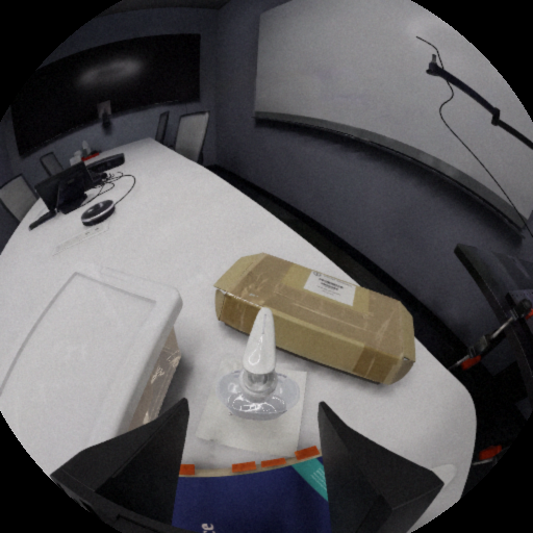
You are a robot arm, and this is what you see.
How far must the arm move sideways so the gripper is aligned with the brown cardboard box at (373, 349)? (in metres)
Something like 0.137 metres to the right.
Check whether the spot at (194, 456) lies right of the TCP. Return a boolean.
false
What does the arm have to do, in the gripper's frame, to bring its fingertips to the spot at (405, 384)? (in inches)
In the end effector's own frame, reaching the spot at (405, 384) takes a move of 8.7 inches to the right, 3.3 inches down and 5.8 inches forward.
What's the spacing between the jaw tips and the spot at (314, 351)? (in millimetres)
The gap is 161 millimetres.
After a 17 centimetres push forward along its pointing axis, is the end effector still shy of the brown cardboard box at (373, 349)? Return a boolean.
false
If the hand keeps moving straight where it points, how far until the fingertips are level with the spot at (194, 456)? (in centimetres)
Roughly 8.4 centimetres.
